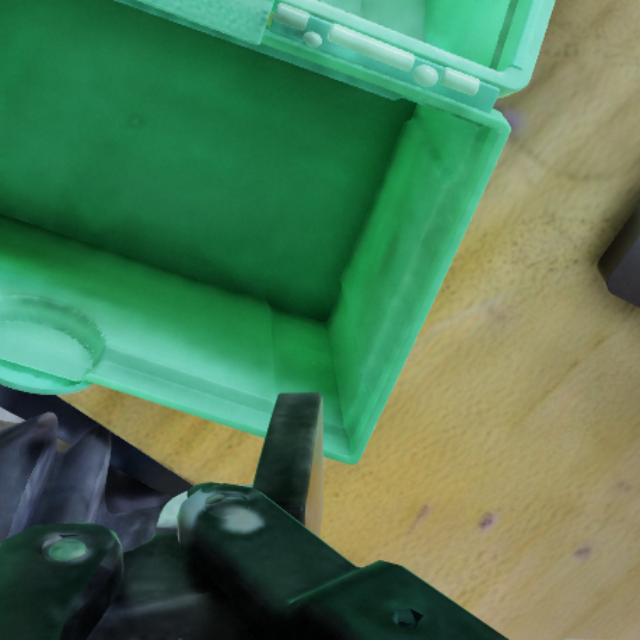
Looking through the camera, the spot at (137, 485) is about 1.347 m away.
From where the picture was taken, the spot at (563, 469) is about 0.278 m away.
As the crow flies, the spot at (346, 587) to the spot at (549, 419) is 0.187 m.
